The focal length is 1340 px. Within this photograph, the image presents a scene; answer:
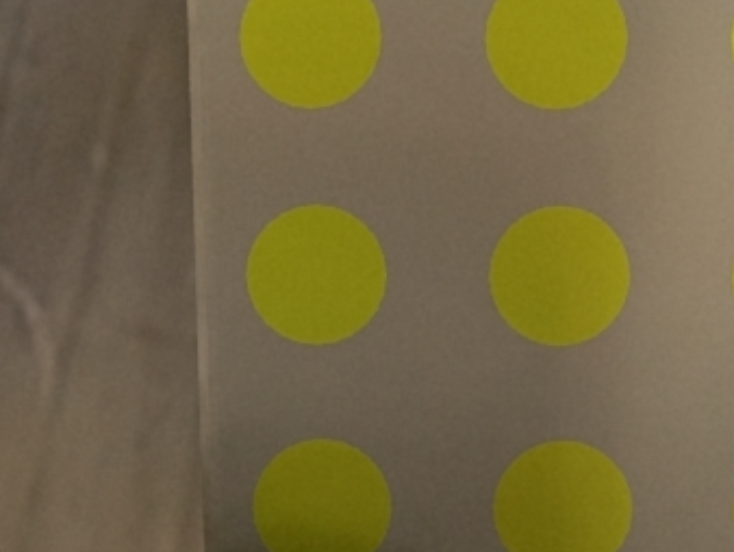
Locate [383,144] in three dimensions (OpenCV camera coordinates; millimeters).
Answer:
(1, -10, 104)

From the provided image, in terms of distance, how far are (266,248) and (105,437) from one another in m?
0.068

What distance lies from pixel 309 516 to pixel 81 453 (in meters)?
0.066

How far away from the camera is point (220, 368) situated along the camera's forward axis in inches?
4.17

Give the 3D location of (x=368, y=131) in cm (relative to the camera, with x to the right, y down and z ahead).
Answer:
(0.0, -1.1, 10.4)

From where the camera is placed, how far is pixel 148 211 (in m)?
0.162

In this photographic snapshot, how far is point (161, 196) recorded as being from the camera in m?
0.162

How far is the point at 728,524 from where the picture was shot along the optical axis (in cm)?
10.6

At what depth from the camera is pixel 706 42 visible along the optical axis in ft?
0.336

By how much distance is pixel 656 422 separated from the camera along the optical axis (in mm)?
105

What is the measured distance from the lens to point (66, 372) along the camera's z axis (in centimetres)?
16.4

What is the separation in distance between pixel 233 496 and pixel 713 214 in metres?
0.044

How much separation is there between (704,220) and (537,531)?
0.028 meters

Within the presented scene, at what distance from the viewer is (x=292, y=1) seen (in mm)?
103

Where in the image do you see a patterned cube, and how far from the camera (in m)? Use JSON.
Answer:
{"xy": [541, 350], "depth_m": 0.105}
